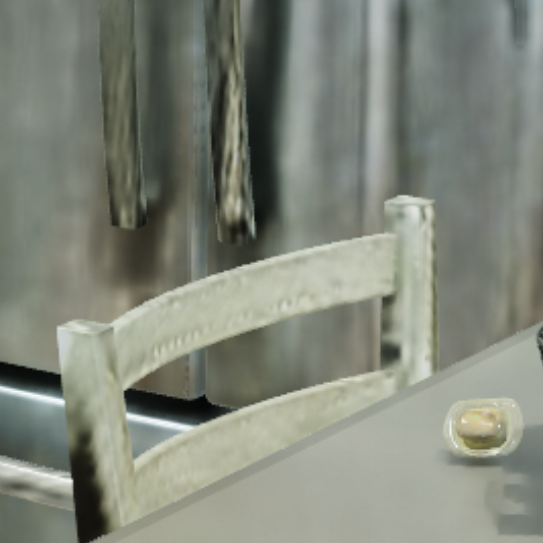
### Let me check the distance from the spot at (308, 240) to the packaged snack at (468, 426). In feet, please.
2.8

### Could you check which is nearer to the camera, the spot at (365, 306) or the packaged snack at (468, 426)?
packaged snack at (468, 426)

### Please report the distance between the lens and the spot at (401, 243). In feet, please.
12.3

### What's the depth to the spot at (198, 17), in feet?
13.5

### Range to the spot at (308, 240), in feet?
13.5

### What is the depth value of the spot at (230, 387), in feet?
13.7

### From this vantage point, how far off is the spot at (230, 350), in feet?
13.6

